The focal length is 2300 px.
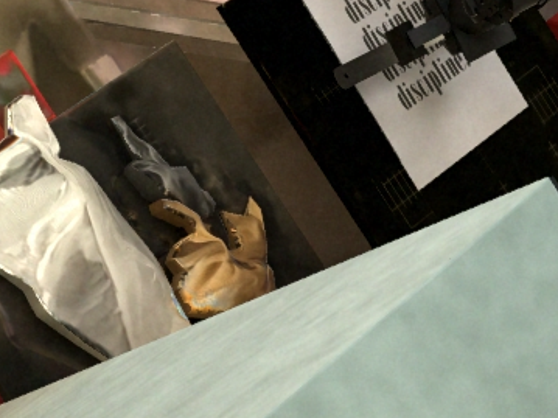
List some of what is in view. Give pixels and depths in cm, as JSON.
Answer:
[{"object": "plastic bag", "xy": [47, 236], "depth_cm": 229.6}, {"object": "dark rag", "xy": [173, 181], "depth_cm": 238.1}, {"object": "tan rag", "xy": [205, 296], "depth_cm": 237.2}]

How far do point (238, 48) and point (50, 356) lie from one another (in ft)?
3.433

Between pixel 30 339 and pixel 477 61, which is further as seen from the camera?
pixel 477 61

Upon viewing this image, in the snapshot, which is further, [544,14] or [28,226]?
[544,14]

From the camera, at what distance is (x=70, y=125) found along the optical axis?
2371mm

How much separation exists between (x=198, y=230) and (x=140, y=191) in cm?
7.2

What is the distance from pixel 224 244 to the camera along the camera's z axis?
239.0 centimetres

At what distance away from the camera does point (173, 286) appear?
7.807 feet

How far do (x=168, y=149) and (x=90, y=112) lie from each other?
3.78 inches

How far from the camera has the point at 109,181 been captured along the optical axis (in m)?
2.379

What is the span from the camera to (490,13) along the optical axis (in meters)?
2.426

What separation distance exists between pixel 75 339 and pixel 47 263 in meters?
0.081

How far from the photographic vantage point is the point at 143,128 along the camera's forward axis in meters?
2.419

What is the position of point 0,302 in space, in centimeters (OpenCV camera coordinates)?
(-27.4, 9.2, 227.4)

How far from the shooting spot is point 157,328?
2.346 m

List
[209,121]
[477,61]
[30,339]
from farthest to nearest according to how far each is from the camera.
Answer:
[477,61], [209,121], [30,339]

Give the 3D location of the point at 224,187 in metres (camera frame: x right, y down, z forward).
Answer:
(-0.058, -0.023, 2.455)

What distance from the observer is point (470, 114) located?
266.8 cm
